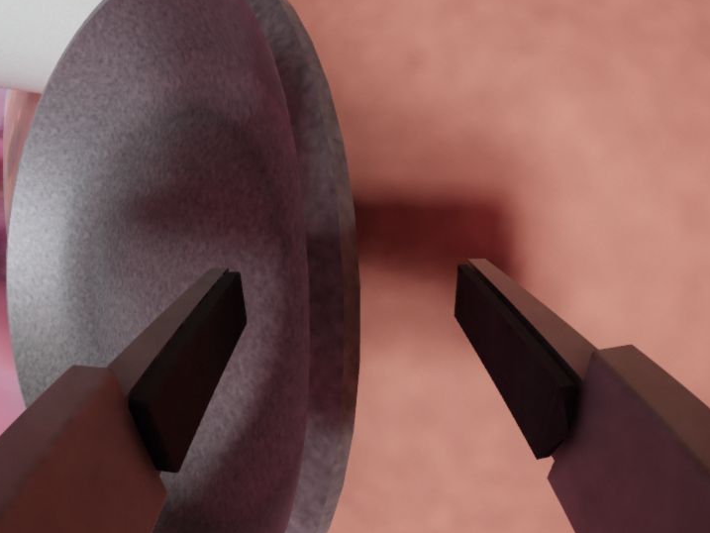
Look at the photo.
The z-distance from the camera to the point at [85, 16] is 233 mm.
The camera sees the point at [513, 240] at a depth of 108 mm.
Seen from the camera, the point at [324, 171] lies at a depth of 65 mm.
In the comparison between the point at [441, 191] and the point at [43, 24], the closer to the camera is the point at [441, 191].
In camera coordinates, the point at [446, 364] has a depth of 117 mm.
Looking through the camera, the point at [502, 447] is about 107 mm away.
